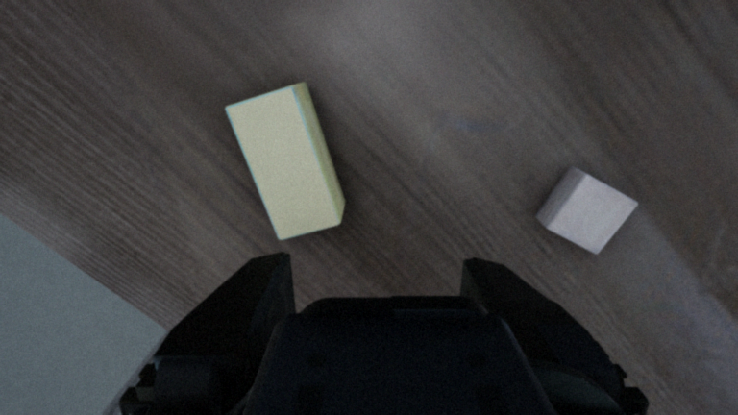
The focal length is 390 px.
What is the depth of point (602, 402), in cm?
6.2
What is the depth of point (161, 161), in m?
0.187
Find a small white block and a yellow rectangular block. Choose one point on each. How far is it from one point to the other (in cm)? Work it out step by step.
Small white block: at (595, 207), depth ≈ 17.3 cm
Yellow rectangular block: at (290, 136), depth ≈ 15.1 cm
Difference across the image ≈ 13.5 cm
Depth difference = 17.3 - 15.1 = 2.2 cm
Total distance = sqrt(difference across the image^2 + depth difference^2) = sqrt(13.5^2 + 2.2^2) = 13.7 cm
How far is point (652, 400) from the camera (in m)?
0.233
